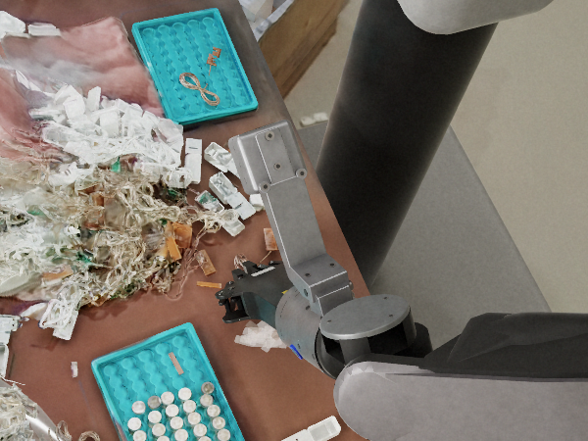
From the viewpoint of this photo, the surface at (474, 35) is 33.9 inches away.
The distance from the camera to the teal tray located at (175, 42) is 38.7 inches.
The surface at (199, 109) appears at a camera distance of 37.3 inches.
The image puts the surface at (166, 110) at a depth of 36.7 inches.
